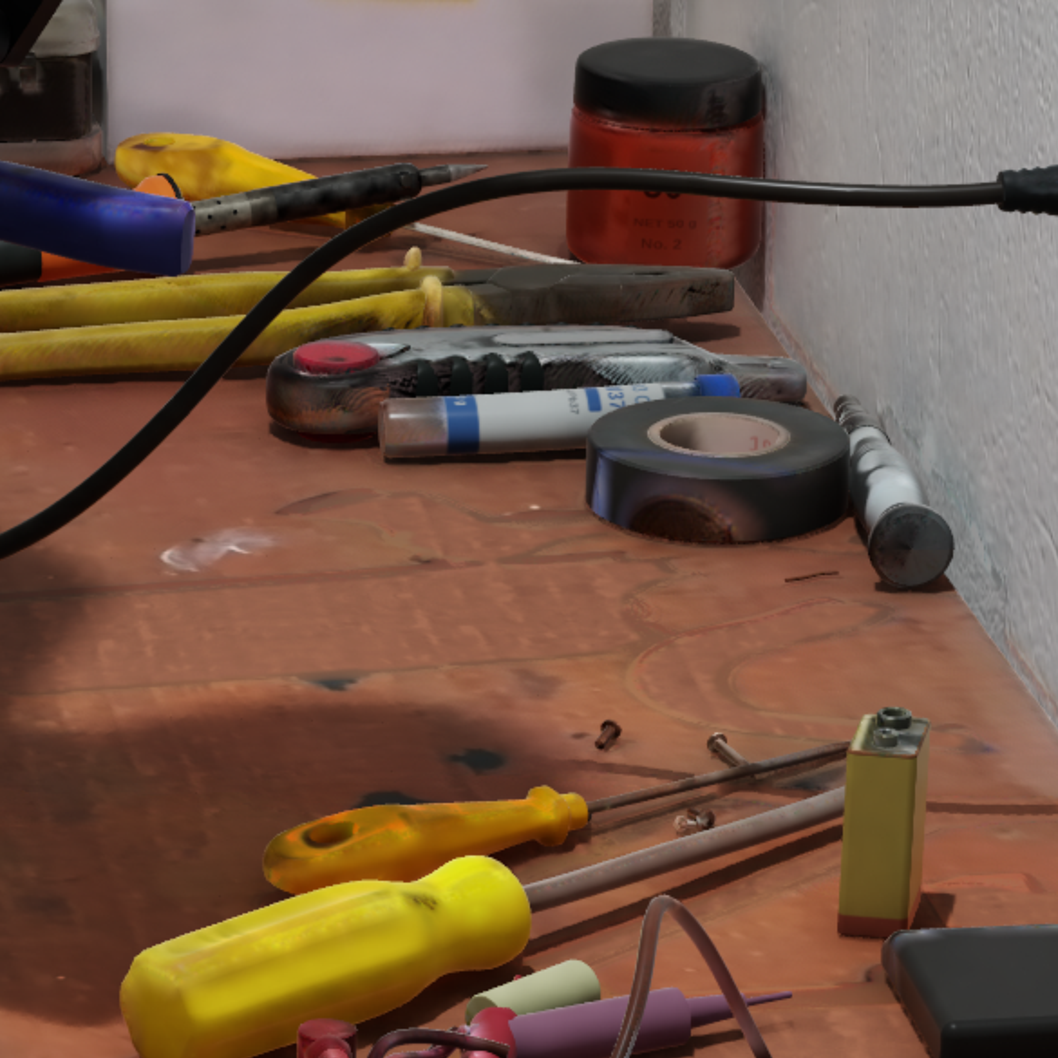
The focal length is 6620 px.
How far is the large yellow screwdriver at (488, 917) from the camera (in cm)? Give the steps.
Actual size ≈ 2.5 cm
Endpoints: (468, 855), (503, 963)
Apparent size = √((503 - 468)² + (963 - 855)²) = 114 px
Distance from the camera = focal length × actual size / apparent size = 6620 × 2.5 / 114 = 145.2 cm
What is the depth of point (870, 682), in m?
1.646
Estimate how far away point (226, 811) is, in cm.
155.0
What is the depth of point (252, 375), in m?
1.870
